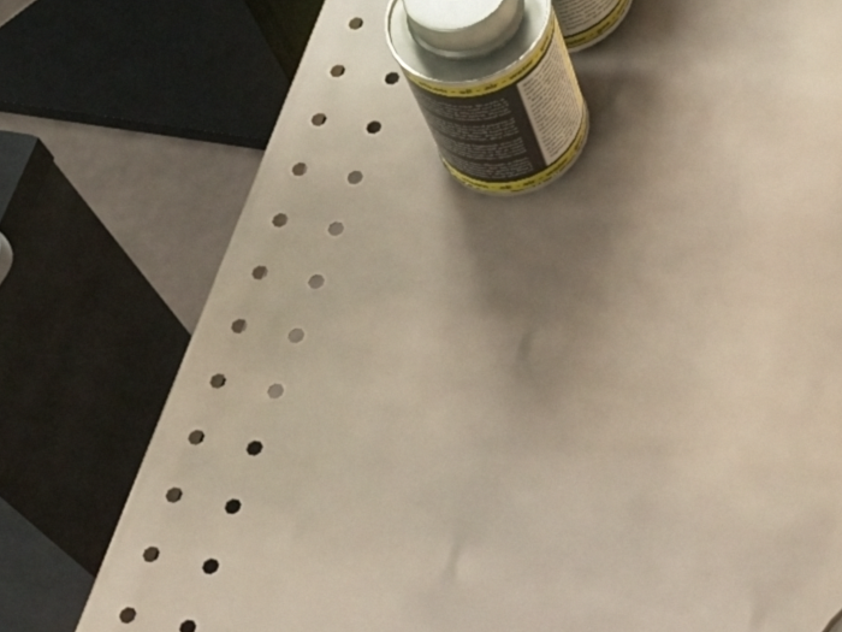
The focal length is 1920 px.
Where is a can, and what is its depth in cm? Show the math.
Pixel: (461, 72)
Edge pixels: (416, 101), (561, 33)
Span in pixels = sqrt((561 - 416)^2 + (101 - 33)^2) = 160 px
Physical span: about 6.3 cm
Depth = focal length * physical span / span in pixels = 1920 * 6.3 / 160 = 75.6 cm
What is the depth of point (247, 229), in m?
0.810
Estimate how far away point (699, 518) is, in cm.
72.5
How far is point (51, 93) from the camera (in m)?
2.205
